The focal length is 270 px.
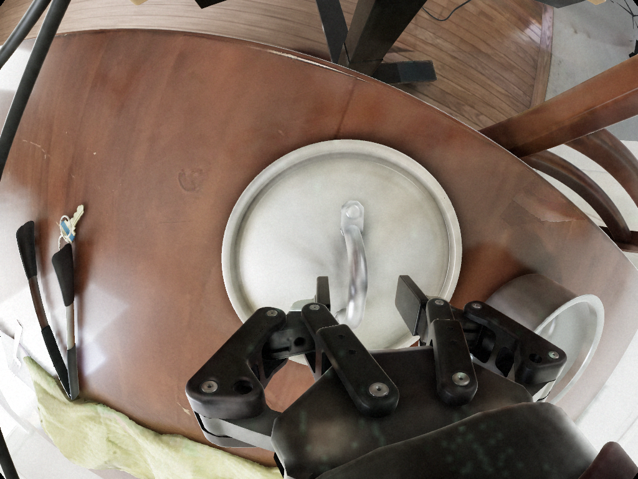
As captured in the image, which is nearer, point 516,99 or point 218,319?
point 218,319

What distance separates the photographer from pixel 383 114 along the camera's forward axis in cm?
18.1

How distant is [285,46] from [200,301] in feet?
3.111

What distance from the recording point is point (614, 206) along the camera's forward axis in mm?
239

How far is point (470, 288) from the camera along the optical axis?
22.0cm

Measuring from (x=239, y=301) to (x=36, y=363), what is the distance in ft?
1.460

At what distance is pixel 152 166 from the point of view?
0.610 feet

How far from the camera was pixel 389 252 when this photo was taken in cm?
19.4

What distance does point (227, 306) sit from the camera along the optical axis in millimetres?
219

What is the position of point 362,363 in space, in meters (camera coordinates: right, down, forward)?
(0.013, 0.038, 0.076)

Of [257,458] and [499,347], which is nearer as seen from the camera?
[499,347]

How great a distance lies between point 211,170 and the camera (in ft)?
0.620

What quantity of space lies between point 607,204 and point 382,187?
390 millimetres

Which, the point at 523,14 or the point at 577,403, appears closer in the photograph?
the point at 577,403

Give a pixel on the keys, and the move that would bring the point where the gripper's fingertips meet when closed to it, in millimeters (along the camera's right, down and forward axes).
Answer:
(66, 229), offset (-281, -41, 24)

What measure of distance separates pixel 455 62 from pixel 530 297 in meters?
1.047

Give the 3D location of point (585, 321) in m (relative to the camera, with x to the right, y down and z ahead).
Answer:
(0.272, 0.083, 0.172)

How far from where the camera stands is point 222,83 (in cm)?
17.2
